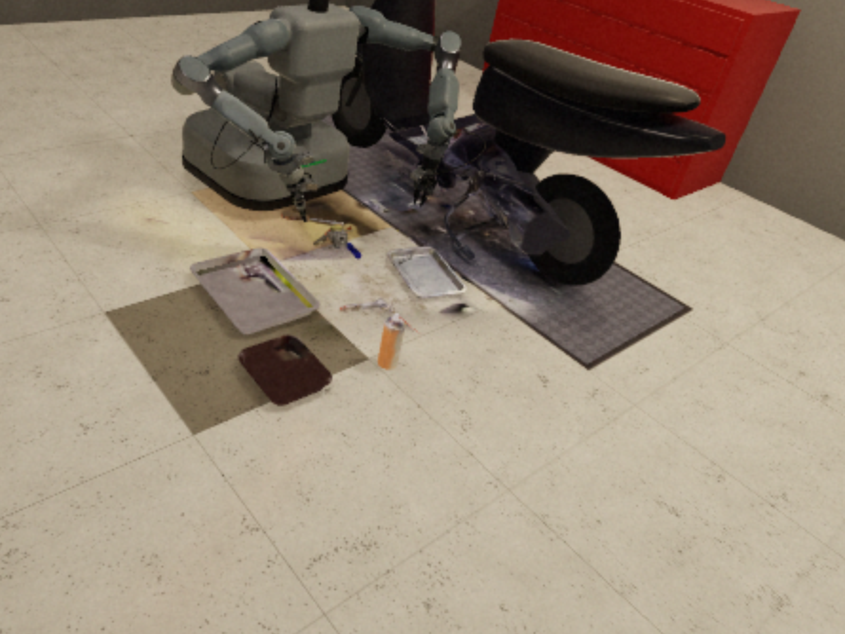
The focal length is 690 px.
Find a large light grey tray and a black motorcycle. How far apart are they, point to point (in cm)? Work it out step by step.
Large light grey tray: pixel (240, 281), depth: about 241.5 cm
Black motorcycle: pixel (608, 105), depth: about 219.1 cm
Gap across the image: about 133.0 cm
Depth gap = 241.5 - 219.1 = 22.4 cm
Total distance = sqrt(gap across the image^2 + depth gap^2) = sqrt(133.0^2 + 22.4^2) = 134.9 cm
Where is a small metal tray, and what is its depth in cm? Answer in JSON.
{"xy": [430, 270], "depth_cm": 264.0}
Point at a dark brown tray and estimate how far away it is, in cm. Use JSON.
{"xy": [278, 367], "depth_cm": 206.4}
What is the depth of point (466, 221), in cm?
300.0
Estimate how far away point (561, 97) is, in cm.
233.3
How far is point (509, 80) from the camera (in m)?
2.460
